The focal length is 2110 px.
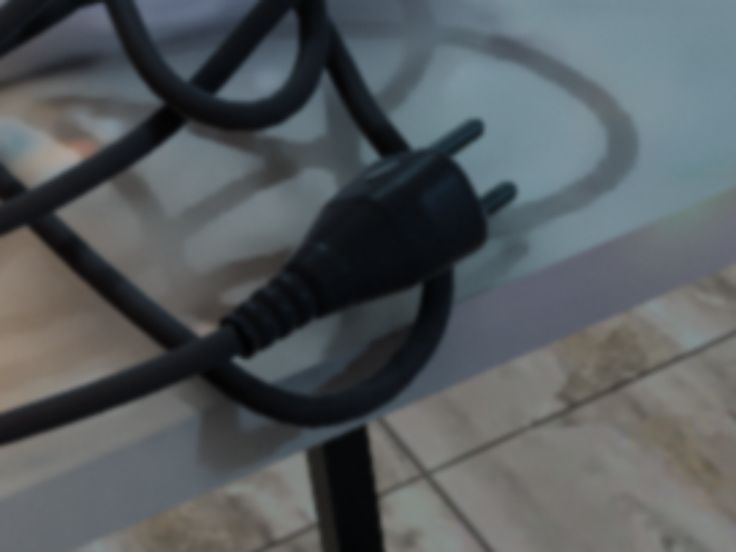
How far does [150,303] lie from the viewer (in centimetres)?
35.9

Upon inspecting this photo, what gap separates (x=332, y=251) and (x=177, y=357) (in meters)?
0.03

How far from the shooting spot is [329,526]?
3.572 feet

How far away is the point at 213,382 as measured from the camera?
1.137ft

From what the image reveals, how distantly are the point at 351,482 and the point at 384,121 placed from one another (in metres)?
0.70

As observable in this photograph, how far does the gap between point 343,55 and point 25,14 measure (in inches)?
2.35

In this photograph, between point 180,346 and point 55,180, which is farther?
point 55,180

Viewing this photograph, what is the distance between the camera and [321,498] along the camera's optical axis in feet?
3.55

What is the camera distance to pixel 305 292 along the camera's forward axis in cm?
34.3

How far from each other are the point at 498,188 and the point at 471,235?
2.1 cm

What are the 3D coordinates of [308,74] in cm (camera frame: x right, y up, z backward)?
(-1.0, 3.5, -37.0)

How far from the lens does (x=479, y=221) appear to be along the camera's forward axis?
1.161ft

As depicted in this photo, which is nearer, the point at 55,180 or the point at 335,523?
the point at 55,180

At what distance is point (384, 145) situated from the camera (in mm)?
378

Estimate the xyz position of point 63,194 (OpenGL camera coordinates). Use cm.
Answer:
(-5.2, 1.4, -36.3)

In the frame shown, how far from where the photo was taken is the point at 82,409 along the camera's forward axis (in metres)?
0.33
